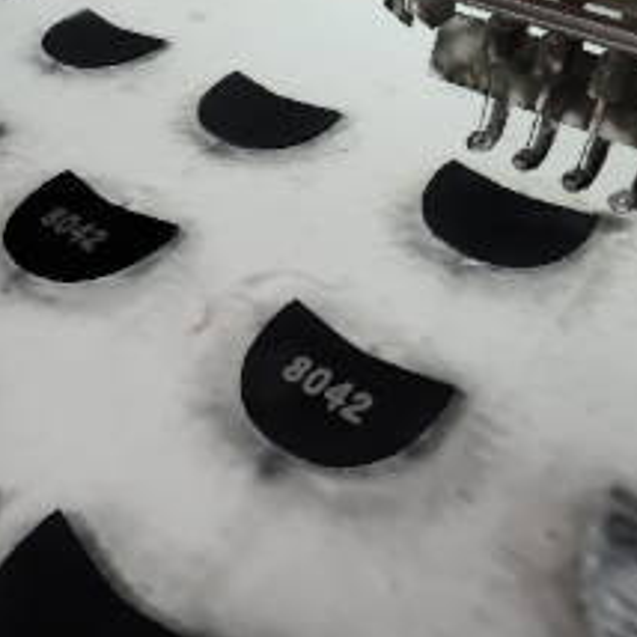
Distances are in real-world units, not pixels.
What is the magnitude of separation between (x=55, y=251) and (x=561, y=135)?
0.600 feet

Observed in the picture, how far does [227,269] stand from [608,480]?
0.120 m

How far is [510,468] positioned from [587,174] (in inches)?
3.40

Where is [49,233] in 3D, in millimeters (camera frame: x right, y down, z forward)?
(-84, -25, 195)

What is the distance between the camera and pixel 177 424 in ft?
0.493

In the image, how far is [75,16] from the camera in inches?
11.72

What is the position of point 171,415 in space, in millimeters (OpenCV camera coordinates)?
(-37, 26, 152)

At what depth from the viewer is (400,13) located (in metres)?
0.173

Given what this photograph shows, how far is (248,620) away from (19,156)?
0.614 feet

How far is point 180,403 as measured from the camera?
15.4 cm

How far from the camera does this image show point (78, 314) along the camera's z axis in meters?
0.176

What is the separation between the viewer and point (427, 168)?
8.72 inches

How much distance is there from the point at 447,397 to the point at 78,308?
108 millimetres

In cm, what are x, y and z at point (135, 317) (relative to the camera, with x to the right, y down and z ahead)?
(-5.2, 0.1, 17.5)

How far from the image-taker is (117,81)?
263 mm

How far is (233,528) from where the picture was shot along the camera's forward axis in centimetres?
13.1

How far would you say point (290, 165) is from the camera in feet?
0.733
